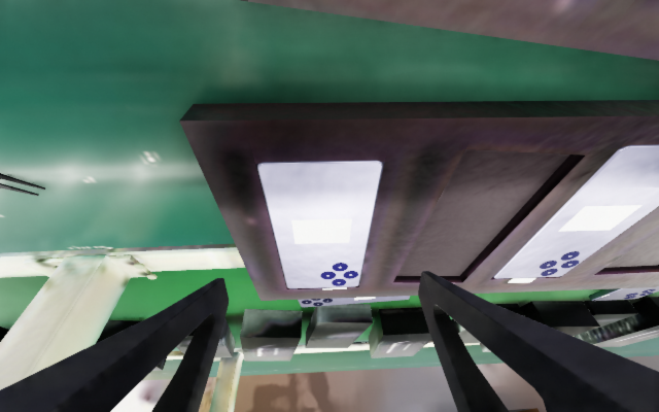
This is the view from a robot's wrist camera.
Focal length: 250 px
estimated depth of the surface at 540,2 = 4 inches.
camera range to the black box near 412,332 = 15 inches.
farther-by the surface at 428,84 vs the surface at 14,405 = 4 inches.
greater camera distance (the surface at 549,318, the surface at 620,167) = The surface at 549,318.
the surface at 45,130 depth estimate = 6 inches.
distance between the black box near 412,332 and the surface at 425,266 = 8 inches.
